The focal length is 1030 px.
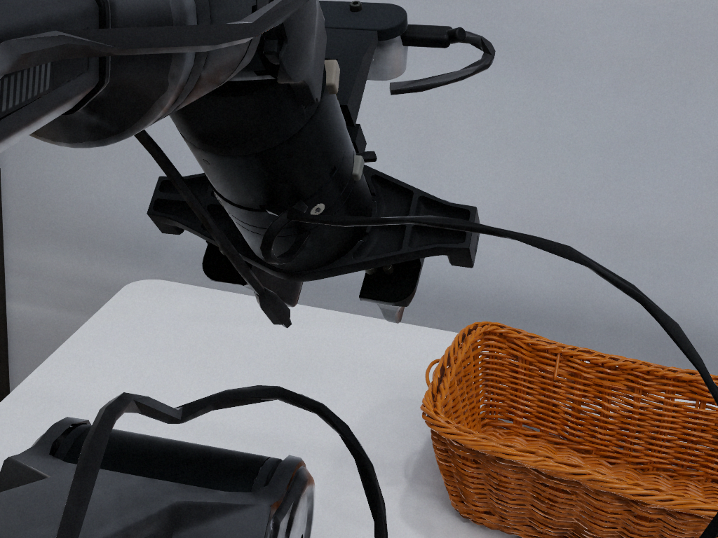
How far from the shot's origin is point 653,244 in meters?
1.024

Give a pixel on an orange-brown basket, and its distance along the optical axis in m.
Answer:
(522,489), 0.735 m

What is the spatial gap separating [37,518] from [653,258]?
86.2 cm

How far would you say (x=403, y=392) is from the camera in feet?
3.139

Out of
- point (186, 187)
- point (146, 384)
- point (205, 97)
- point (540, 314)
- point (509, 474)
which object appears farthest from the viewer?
point (540, 314)

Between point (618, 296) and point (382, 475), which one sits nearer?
point (382, 475)

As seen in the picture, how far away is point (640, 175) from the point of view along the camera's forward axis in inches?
39.41

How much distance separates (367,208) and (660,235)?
660 millimetres

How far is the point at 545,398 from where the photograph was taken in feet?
2.874

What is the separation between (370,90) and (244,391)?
0.720 m

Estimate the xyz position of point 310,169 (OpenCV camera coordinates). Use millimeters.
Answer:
(-17, -36, 371)

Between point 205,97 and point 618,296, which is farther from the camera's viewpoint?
point 618,296

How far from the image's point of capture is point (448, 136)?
1026 mm

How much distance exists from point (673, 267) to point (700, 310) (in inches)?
2.14

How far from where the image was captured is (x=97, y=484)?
1.016ft

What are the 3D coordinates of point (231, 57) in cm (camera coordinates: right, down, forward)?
(-3.3, -5.5, 27.0)

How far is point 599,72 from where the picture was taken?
3.192 ft

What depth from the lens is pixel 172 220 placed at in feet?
1.487
